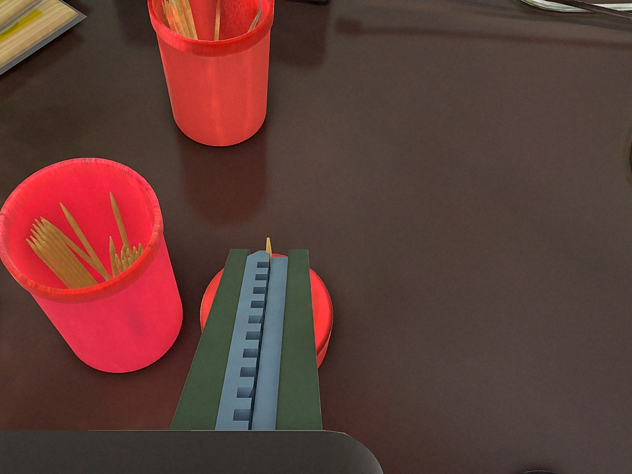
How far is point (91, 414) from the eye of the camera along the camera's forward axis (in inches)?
9.37

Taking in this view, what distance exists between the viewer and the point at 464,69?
0.342 meters

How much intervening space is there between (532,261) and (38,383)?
0.702 ft

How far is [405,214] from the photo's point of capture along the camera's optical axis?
0.293 meters

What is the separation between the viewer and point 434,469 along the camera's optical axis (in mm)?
238

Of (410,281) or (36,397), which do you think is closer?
(36,397)

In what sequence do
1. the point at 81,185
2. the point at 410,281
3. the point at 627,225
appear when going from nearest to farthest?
the point at 81,185
the point at 410,281
the point at 627,225

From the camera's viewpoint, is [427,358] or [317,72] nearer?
[427,358]

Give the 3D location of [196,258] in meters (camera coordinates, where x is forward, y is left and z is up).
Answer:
(0.273, 0.052, -0.009)

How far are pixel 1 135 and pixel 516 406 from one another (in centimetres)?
25.9

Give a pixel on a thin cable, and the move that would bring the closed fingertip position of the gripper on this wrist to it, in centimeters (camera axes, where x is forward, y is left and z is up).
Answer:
(589, 6), offset (23.4, -16.2, 14.2)

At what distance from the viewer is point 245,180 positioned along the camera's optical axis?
295 mm

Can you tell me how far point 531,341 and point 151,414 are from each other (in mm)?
157

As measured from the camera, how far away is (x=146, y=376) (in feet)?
0.809

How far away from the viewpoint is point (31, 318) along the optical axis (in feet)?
0.835

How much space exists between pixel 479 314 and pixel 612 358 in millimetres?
58

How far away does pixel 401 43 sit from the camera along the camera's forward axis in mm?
348

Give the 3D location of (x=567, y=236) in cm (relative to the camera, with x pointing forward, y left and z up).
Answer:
(29.5, -11.7, 0.0)
